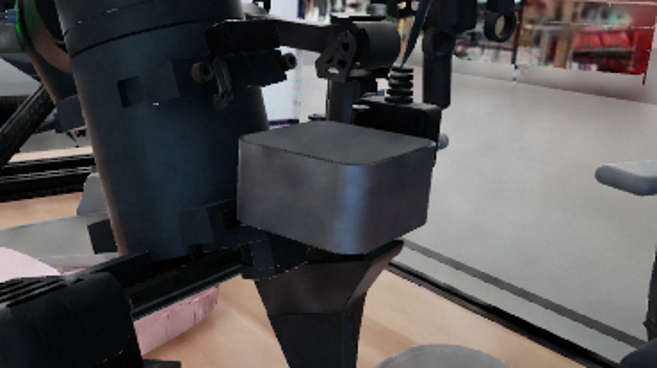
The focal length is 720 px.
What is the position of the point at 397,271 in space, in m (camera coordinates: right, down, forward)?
(0.052, 0.067, 0.553)

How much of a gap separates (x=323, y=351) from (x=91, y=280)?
12.3 centimetres

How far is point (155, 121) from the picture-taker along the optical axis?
0.200 metres

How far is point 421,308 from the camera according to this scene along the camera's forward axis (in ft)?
1.611

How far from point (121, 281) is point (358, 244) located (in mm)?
70

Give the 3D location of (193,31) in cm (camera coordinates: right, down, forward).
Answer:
(-3.8, -4.3, 20.2)

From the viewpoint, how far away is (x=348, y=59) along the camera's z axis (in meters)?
0.873

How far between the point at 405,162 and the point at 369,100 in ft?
0.128

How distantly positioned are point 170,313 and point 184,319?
0.015 metres

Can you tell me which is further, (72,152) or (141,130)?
(72,152)

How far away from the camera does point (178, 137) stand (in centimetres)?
20.1

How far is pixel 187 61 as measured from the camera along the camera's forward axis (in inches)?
7.73

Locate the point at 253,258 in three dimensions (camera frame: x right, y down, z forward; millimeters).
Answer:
(-22, 22, 206)

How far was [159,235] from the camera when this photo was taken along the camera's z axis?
0.670 feet

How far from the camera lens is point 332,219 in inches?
6.85

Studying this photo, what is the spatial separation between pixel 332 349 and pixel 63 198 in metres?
0.482

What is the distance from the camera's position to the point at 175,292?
212 mm

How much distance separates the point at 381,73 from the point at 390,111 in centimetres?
73.5

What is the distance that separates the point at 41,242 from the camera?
0.498 m
